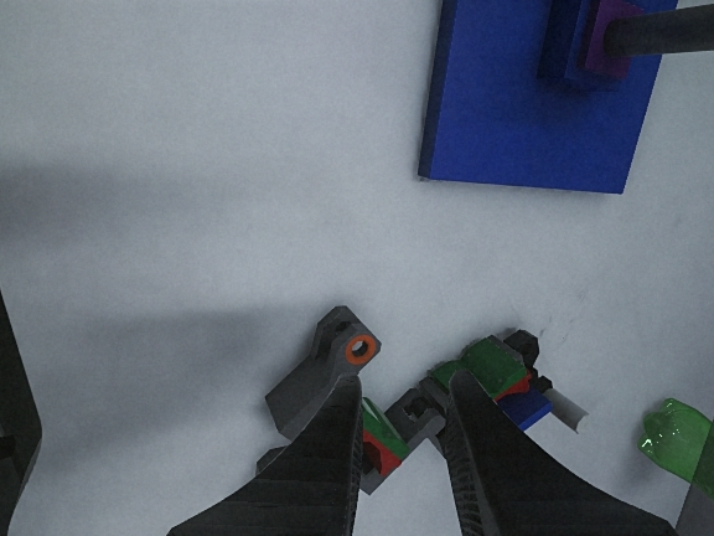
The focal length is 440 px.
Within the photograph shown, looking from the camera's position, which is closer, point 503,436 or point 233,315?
point 503,436

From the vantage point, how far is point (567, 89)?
222mm

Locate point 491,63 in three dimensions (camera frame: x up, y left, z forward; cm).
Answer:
(9.4, -6.2, 20.0)

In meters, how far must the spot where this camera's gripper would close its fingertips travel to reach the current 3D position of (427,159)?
0.125

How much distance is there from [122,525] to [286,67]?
0.720 ft

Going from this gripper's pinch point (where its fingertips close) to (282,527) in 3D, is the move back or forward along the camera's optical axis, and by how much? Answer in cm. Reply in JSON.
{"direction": "back", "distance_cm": 6.5}

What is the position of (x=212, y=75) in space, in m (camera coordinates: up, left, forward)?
(0.072, 0.053, 0.171)

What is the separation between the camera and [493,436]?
84 mm

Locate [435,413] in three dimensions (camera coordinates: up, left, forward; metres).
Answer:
(-0.080, -0.044, 0.242)

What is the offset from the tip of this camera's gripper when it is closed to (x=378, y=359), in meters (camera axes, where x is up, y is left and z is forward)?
(-0.014, 0.001, 0.125)

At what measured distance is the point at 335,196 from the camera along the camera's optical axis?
0.206 meters

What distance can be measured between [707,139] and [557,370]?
200mm

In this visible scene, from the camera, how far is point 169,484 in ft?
0.726

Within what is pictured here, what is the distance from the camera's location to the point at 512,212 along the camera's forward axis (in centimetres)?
25.1

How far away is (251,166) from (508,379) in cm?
17.0

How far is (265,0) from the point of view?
0.169 meters

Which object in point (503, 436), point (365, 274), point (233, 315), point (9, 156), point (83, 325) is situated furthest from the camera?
point (365, 274)

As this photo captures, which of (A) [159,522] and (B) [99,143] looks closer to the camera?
(B) [99,143]

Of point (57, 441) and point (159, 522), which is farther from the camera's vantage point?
point (159, 522)

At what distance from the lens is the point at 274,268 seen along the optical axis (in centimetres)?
20.6

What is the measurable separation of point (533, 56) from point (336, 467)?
20.8 centimetres

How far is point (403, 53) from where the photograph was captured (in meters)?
0.196

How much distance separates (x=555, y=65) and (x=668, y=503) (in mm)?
550

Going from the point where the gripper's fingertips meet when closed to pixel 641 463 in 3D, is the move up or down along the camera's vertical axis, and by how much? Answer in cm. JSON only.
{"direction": "down", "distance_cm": 16.3}

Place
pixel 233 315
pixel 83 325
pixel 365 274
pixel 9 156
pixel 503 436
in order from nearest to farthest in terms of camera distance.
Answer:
pixel 503 436 < pixel 9 156 < pixel 83 325 < pixel 233 315 < pixel 365 274

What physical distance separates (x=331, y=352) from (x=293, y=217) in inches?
2.50

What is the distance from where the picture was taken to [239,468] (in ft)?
0.770
